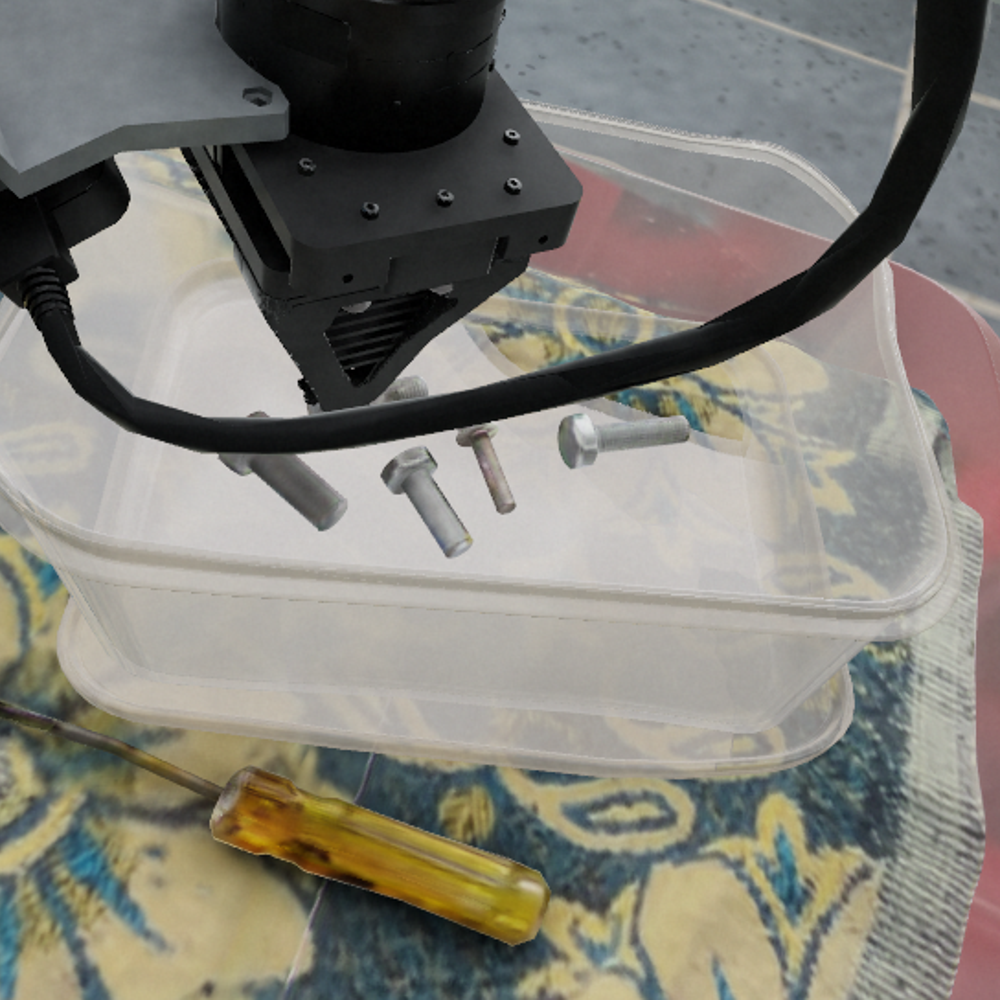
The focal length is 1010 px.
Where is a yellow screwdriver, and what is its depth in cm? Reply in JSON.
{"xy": [375, 855], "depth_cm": 23.4}
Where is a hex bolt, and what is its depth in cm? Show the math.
Pixel: (456, 539)
Edge pixels: (398, 454), (463, 552)
Size in pixels = sqrt((463 - 398)^2 + (552 - 454)^2) = 118 px
Physical size: about 3.5 cm
Depth = focal length * physical size / size in pixels = 1010 * 3.5 / 118 = 30.0 cm
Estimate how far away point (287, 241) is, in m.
0.19
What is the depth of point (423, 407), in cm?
15.6
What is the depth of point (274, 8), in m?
0.18
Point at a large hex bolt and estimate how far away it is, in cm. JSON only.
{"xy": [284, 475], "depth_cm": 29.1}
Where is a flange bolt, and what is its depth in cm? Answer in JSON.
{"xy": [480, 436], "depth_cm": 31.8}
